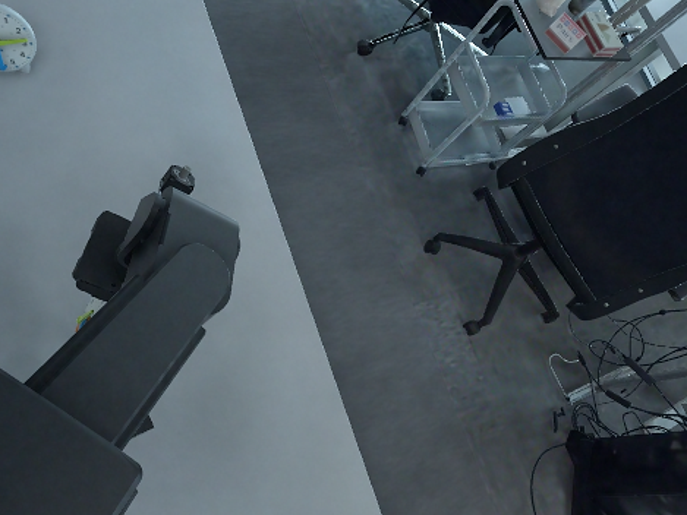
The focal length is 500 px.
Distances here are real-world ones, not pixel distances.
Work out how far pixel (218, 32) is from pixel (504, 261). 1.31 m
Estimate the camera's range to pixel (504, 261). 1.81 m
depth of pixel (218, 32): 1.81 m
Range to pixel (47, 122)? 0.68 m
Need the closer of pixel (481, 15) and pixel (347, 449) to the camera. pixel (347, 449)
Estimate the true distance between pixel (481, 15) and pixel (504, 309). 1.05 m
